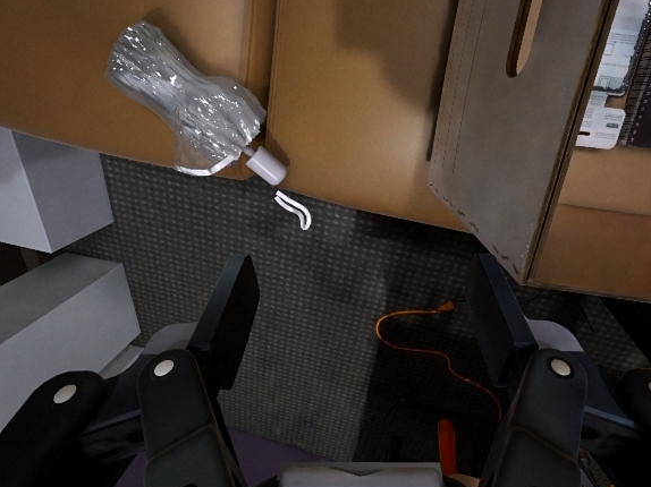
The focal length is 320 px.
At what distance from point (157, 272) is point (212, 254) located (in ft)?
0.941

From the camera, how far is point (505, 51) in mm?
185

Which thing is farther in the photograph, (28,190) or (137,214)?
(137,214)

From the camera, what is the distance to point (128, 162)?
3.789 ft

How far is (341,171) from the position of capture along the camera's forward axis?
48.2 centimetres

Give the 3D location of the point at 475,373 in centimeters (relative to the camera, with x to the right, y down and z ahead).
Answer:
(59.2, 49.9, 122.3)

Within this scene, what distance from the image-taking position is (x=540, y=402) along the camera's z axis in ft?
0.214

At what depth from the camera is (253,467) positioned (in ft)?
5.501

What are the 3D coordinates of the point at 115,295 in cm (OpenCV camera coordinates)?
(-82.2, 19.5, 140.5)

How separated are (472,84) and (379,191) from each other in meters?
0.250

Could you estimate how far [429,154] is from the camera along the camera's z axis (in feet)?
1.388

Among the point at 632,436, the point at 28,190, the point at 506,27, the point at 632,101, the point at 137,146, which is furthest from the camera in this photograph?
the point at 28,190

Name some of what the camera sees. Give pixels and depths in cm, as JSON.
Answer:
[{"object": "clear folded umbrella", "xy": [195, 122], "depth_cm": 43.0}, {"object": "spiral notebook", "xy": [647, 125], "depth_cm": 32.3}]

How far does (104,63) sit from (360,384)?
1.354 m

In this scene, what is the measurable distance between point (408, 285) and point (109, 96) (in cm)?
93.5

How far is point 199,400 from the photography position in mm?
74

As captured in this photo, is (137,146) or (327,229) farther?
(327,229)

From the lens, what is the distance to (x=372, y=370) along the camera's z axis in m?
1.356
